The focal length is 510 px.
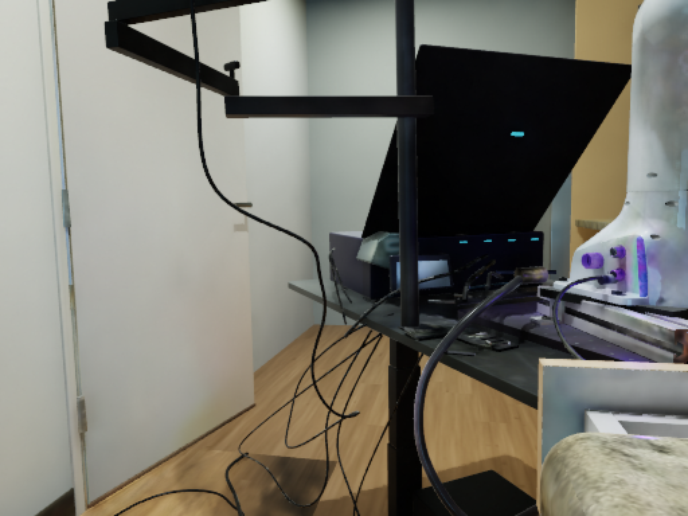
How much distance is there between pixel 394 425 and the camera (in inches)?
52.03

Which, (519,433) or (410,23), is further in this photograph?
(519,433)

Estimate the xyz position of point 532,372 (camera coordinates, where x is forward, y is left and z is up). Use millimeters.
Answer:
(568, -212, -129)

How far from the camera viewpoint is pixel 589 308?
678 mm

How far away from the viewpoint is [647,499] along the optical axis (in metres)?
0.120

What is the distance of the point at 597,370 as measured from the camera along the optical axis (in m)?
0.355

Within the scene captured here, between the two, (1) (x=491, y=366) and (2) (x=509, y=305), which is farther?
(2) (x=509, y=305)

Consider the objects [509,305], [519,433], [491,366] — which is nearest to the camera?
[491,366]

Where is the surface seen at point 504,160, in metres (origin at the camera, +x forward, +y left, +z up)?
(0.976, -0.310, 0.188)

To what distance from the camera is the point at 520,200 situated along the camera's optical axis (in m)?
1.076

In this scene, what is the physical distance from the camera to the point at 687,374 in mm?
343

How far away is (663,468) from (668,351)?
0.485 meters

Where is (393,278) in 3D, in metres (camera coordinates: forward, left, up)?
(0.932, -0.091, -0.038)

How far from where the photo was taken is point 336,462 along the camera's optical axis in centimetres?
184.8

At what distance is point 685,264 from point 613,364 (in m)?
0.336

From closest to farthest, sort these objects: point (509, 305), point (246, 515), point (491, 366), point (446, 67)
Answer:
1. point (491, 366)
2. point (446, 67)
3. point (509, 305)
4. point (246, 515)

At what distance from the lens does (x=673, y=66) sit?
0.567 metres

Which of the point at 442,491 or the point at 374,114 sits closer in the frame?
the point at 442,491

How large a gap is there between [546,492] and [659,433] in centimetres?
24.4

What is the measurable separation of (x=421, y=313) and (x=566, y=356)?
299 mm

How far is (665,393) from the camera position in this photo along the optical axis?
0.347 m

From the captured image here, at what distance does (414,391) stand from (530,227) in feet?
1.680

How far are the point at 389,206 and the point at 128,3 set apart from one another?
615 mm
